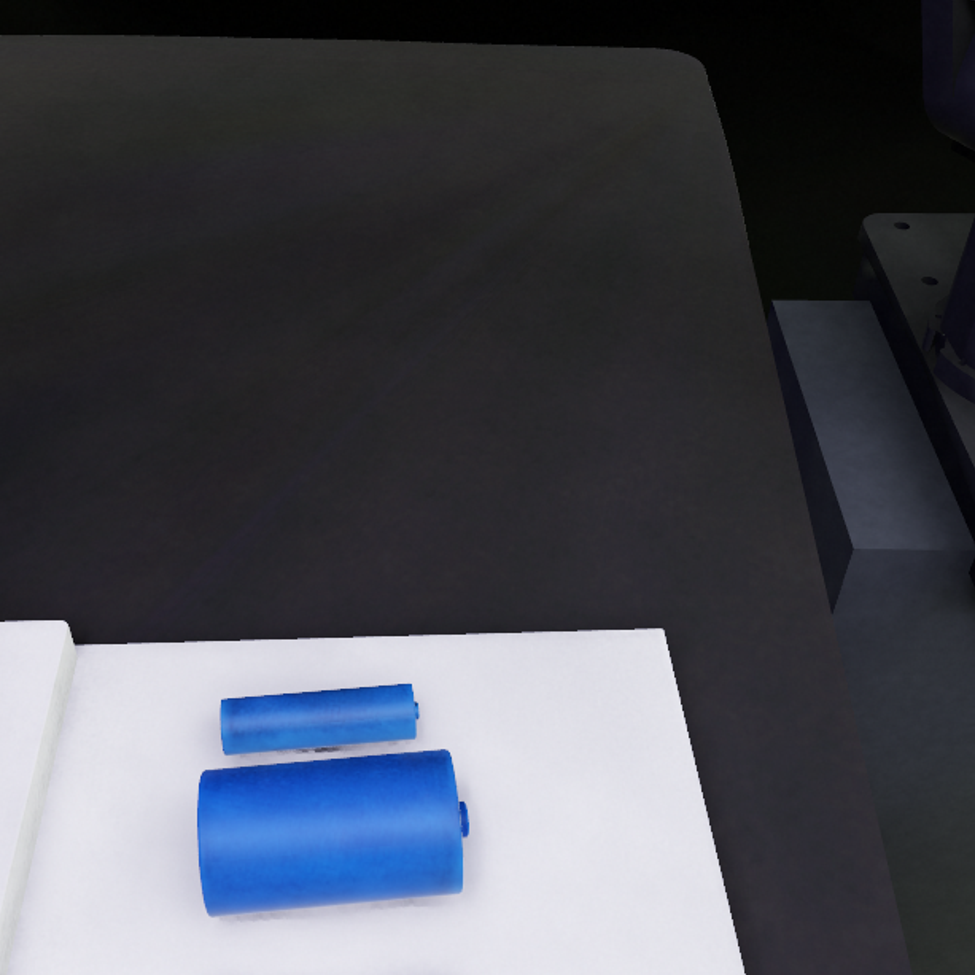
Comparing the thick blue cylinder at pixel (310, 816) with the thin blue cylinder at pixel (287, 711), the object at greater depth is the thin blue cylinder.
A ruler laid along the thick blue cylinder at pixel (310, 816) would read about 6.0 centimeters.
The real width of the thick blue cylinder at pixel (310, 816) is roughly 3.2 centimeters.
